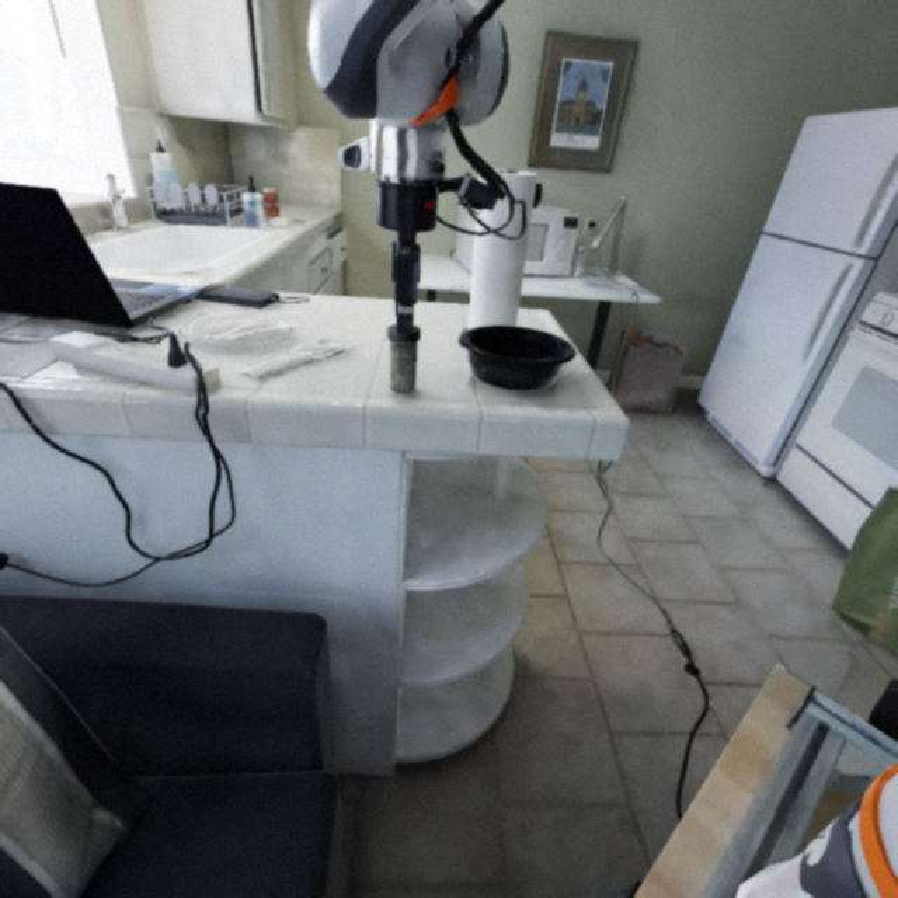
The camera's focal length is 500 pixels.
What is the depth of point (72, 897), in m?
0.566
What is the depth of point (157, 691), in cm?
66.5
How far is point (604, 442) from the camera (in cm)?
69.0
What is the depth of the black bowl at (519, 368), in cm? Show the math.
Actual size ≈ 13.9 cm
Edge pixels: (467, 352), (563, 364)
Size in the image = sqrt((563 - 467)^2 + (364 - 352)^2) = 97 px
Distance from the camera = focal length * actual size / size in the image = 500 * 13.9 / 97 = 71.6 cm
